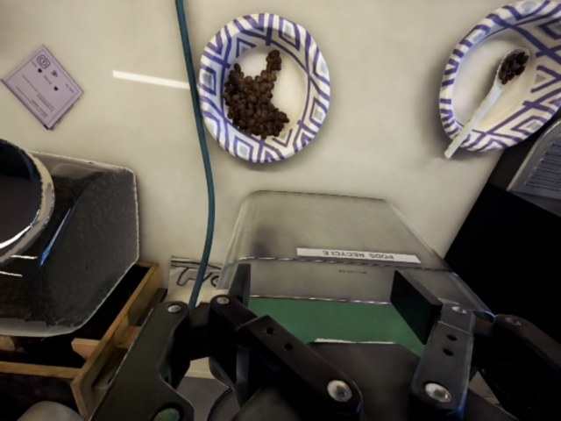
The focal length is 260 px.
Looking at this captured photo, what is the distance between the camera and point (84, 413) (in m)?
0.29

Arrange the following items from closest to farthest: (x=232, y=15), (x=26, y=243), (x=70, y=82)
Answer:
(x=26, y=243)
(x=232, y=15)
(x=70, y=82)

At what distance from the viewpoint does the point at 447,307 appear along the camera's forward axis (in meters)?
0.11

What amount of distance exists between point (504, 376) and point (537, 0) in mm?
359

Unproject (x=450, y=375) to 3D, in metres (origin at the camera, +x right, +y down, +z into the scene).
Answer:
(0.047, 0.045, 0.071)

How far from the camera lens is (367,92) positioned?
1.073ft

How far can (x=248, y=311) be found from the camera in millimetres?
101

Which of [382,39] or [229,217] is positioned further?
[229,217]

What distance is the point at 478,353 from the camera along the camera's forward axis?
0.11 meters

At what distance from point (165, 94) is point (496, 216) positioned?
0.47m

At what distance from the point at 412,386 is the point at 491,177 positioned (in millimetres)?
415

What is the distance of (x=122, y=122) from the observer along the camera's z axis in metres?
0.34

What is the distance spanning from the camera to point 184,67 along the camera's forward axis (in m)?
0.31

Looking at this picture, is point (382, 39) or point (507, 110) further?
point (507, 110)

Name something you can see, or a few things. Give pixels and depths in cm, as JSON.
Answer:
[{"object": "white plastic spoon", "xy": [486, 103], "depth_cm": 30.3}, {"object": "blue cable", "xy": [209, 178], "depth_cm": 32.2}]

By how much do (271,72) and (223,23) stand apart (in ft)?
0.24

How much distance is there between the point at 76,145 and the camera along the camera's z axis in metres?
0.36

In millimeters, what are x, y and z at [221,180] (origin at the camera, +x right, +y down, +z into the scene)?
(-87, -44, 379)
